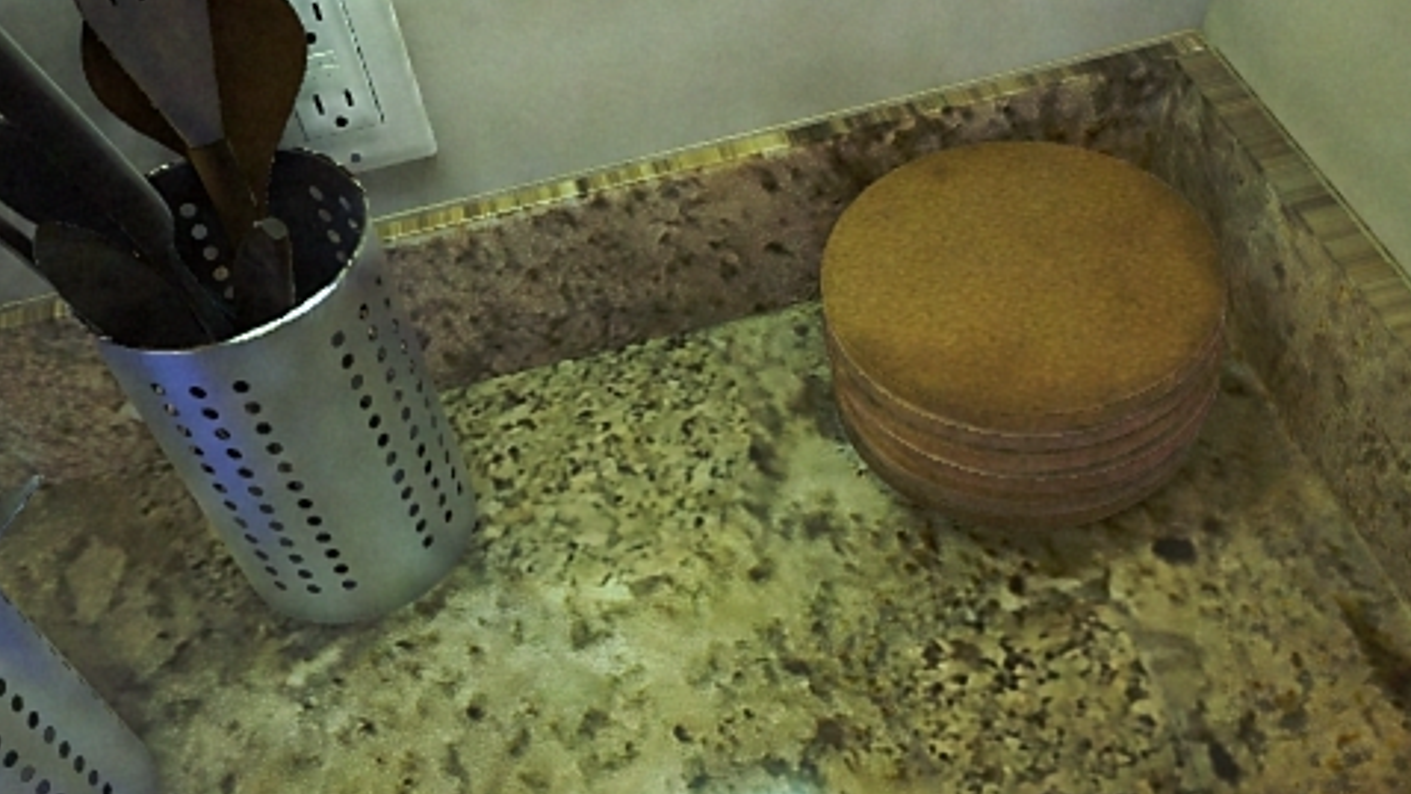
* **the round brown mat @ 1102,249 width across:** 0.178 m
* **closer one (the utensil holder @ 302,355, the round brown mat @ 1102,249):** The utensil holder
